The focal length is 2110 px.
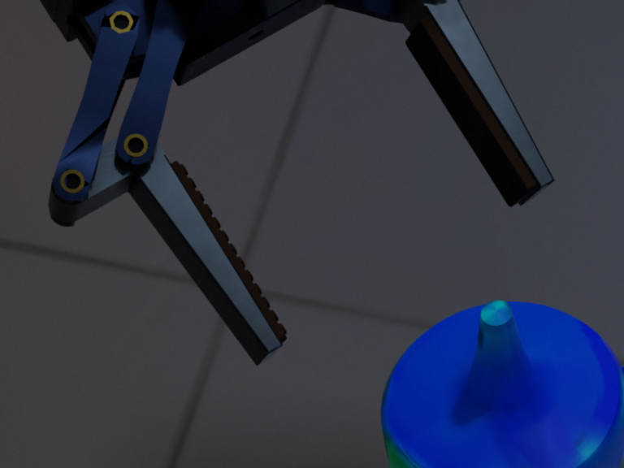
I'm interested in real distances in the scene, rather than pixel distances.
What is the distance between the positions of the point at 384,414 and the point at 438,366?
18 millimetres

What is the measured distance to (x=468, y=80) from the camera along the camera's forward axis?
1.806 ft

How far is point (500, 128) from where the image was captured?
549 millimetres

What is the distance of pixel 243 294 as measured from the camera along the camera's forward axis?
1.733ft

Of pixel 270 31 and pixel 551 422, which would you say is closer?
pixel 551 422

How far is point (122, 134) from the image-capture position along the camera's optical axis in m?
0.527

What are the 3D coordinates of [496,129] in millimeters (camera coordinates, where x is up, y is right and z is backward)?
(27, 48, -549)

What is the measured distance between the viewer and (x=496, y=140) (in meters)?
0.548

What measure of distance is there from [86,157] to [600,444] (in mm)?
145

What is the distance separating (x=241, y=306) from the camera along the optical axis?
0.528 m

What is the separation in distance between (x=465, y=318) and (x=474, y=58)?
69 millimetres

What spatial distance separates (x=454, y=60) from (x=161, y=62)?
0.078 m

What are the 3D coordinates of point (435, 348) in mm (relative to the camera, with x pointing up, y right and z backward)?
(-29, 31, -537)

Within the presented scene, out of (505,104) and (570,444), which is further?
(505,104)

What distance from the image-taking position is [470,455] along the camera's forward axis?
516mm

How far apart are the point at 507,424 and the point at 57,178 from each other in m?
0.127

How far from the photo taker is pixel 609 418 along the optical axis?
0.518m

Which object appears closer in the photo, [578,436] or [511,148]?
[578,436]

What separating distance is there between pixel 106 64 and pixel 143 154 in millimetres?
25

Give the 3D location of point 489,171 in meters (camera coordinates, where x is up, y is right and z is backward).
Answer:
(0.017, 0.048, -0.565)

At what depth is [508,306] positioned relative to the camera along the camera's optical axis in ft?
1.622
